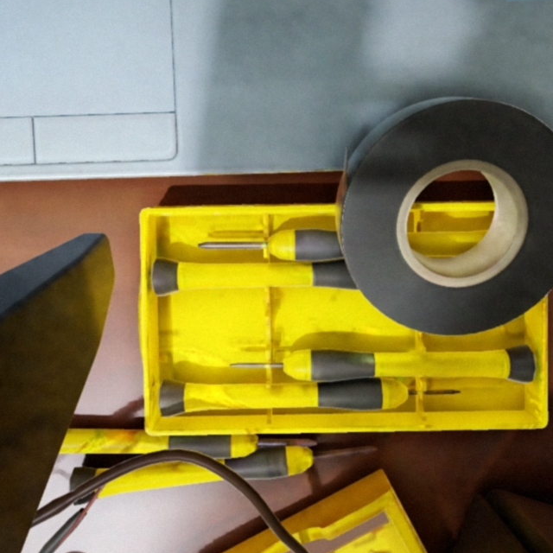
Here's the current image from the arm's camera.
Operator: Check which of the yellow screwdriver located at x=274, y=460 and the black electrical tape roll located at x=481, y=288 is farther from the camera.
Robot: The yellow screwdriver
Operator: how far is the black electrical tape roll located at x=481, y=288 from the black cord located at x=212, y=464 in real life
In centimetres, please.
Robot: 9.9 centimetres
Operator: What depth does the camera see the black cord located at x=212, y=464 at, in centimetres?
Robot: 17.9 centimetres
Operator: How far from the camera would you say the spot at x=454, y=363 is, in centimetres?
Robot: 19.6 centimetres
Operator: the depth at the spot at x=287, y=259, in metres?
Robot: 0.199 metres
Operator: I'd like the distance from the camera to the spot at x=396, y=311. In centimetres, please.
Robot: 17.9 centimetres
